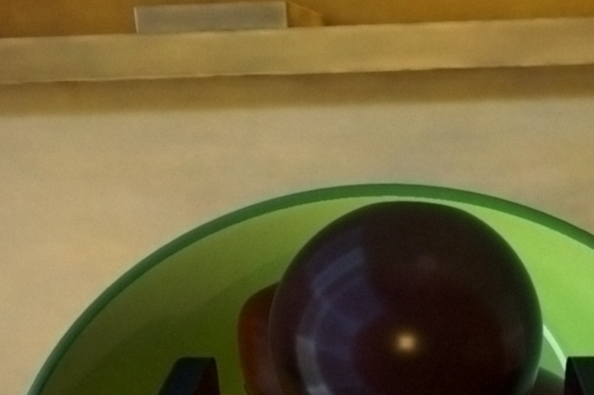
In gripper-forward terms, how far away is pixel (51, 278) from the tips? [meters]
0.074 metres ahead.
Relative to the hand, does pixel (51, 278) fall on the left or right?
That's left.
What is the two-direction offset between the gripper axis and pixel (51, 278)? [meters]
Move 0.100 metres to the left and 0.011 metres down.
